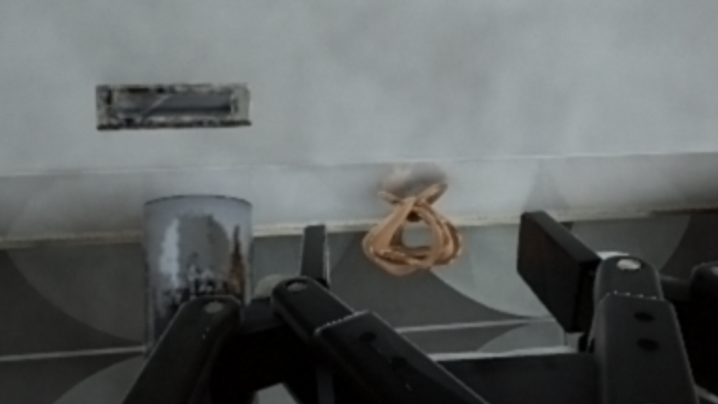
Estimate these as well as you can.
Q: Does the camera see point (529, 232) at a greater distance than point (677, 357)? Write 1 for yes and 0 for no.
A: 1
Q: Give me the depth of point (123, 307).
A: 27.9 centimeters.
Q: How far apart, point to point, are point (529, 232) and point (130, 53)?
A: 14.8 centimeters.
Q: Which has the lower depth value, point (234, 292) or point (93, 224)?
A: Point (234, 292).
